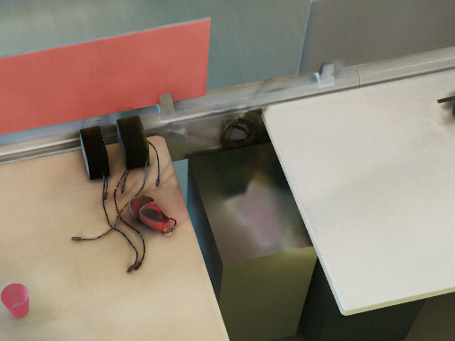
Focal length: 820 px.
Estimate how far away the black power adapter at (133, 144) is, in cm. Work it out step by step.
Physical span: about 15.8 cm
Edges: (126, 117), (140, 167)
Span in pixels = sqrt((140 - 126)^2 + (167 - 117)^2) = 52 px
Distance from the camera = focal length * physical span / span in pixels = 820 * 15.8 / 52 = 249.2 cm
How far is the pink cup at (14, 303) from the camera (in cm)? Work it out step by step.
Physical span: about 9.3 cm
Edges: (14, 283), (14, 317)
Span in pixels = 317 - 283 = 34 px
Distance from the camera = focal length * physical span / span in pixels = 820 * 9.3 / 34 = 224.3 cm
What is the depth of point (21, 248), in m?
2.39
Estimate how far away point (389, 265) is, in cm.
228.8
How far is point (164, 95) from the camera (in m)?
2.53
